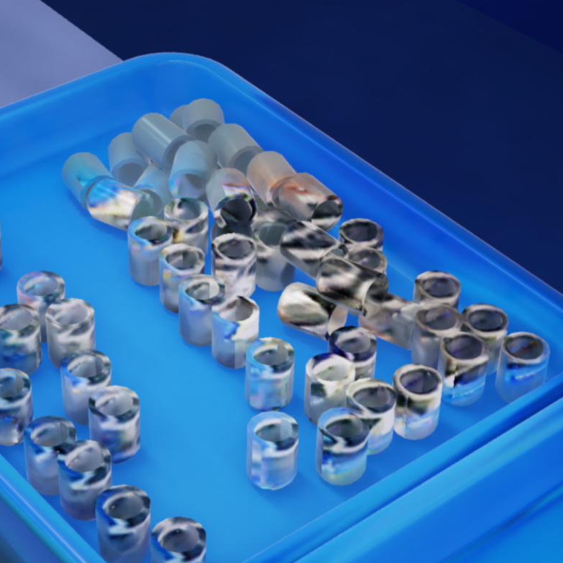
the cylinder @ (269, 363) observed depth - 851mm
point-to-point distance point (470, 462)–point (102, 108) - 393mm
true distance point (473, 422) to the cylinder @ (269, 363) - 109mm
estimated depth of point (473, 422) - 845mm
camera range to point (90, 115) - 1028mm
